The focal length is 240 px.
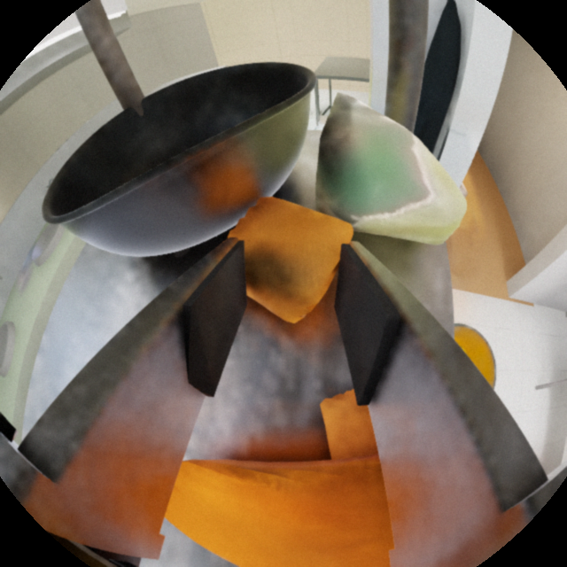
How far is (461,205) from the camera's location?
0.234ft

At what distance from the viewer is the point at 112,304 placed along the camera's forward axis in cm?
13.1

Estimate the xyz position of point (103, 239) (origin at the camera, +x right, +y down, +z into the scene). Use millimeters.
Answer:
(-85, -21, 87)

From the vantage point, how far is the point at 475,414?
0.060 ft

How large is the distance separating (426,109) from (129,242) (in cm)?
93.8

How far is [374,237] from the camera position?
127 millimetres

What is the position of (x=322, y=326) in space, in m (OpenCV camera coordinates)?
(0.018, 0.020, 0.108)

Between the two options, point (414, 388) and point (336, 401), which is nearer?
point (414, 388)

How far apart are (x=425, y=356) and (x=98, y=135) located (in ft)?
0.855

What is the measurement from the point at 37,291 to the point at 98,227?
5.801 ft

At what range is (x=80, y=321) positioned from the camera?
129mm

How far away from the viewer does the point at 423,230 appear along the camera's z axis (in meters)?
0.088

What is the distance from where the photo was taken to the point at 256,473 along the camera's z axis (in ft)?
0.190

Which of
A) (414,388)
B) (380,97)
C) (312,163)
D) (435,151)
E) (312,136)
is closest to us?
(414,388)

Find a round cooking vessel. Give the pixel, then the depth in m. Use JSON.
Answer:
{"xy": [149, 163], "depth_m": 0.189}

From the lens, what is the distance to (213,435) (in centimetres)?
9.0

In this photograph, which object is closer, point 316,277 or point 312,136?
point 316,277

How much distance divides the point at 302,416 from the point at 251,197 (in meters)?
0.102
